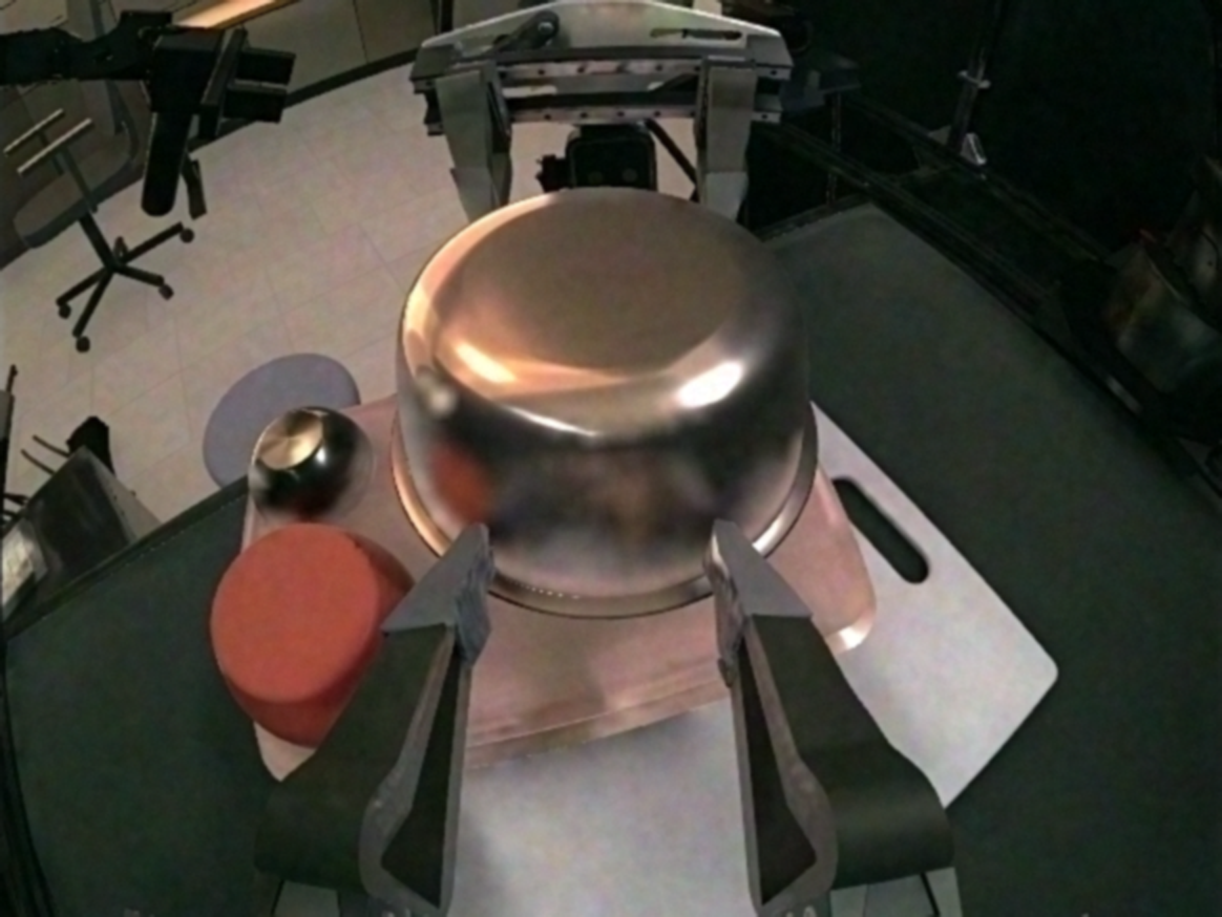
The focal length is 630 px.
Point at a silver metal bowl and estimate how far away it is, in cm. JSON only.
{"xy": [516, 384], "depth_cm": 11.5}
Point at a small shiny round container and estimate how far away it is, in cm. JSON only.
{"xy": [314, 465], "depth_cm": 19.4}
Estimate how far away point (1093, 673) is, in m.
0.274
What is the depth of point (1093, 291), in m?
0.413
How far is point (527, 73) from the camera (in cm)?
20.8
